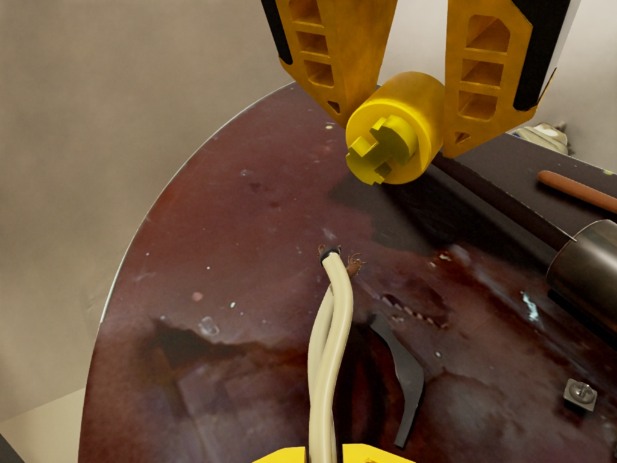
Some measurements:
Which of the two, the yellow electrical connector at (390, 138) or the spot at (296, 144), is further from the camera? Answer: the spot at (296, 144)
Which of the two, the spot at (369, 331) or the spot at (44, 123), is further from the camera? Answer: the spot at (44, 123)
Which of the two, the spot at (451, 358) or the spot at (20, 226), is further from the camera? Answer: the spot at (20, 226)
